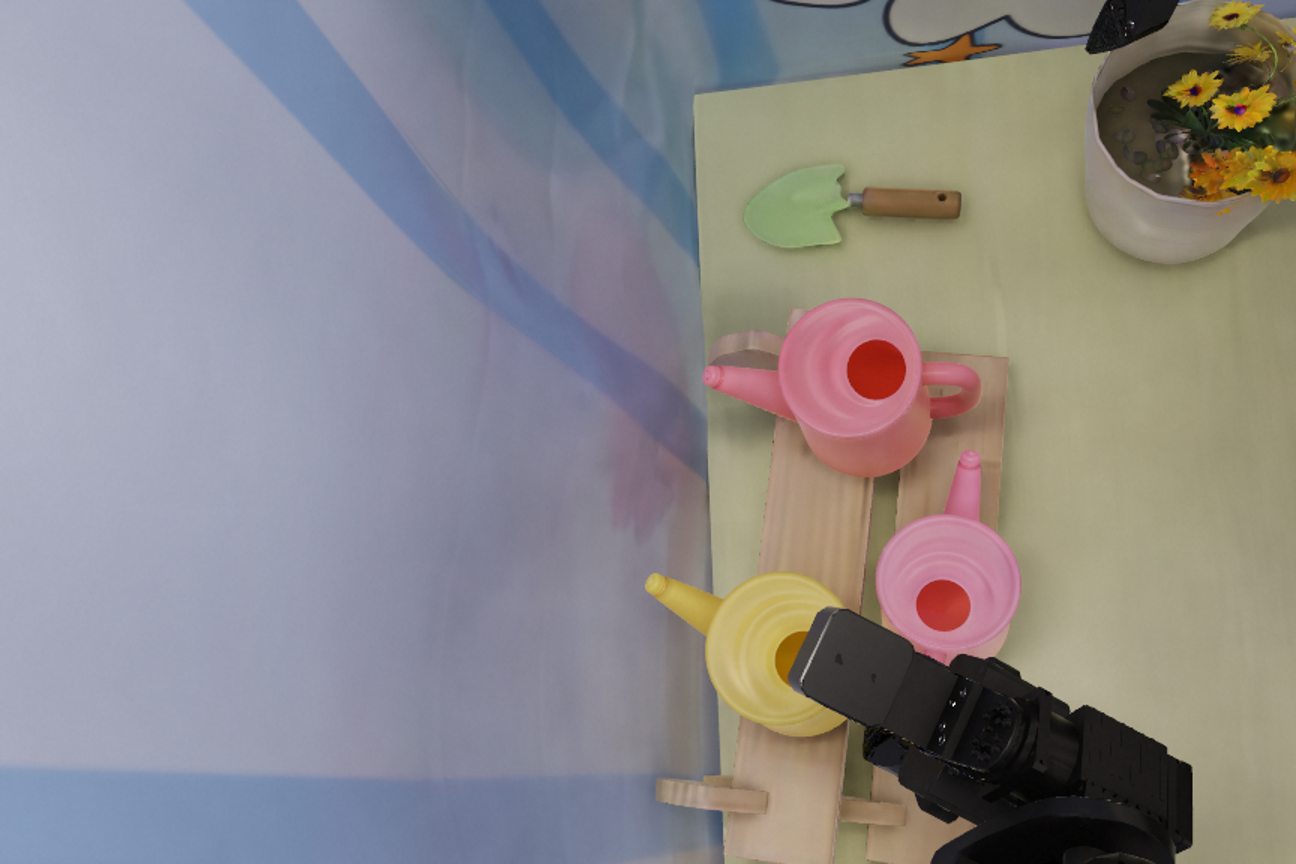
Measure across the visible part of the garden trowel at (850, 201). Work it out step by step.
True size ≈ 17.8 cm
Endpoints: (742, 215), (941, 190)
Size in the image = √((941 − 742)² + (215 − 190)²) = 201 px
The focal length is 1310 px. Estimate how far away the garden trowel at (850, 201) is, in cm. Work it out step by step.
Distance from the camera = focal length × true size ÷ size in the image = 1310 × 17.8 ÷ 201 = 116.0 cm
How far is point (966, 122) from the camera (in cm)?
117.0
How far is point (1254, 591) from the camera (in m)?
1.020
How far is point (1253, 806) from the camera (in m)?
0.980
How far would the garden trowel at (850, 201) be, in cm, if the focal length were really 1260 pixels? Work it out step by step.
Distance from the camera = focal length × true size ÷ size in the image = 1260 × 17.8 ÷ 201 = 111.6 cm
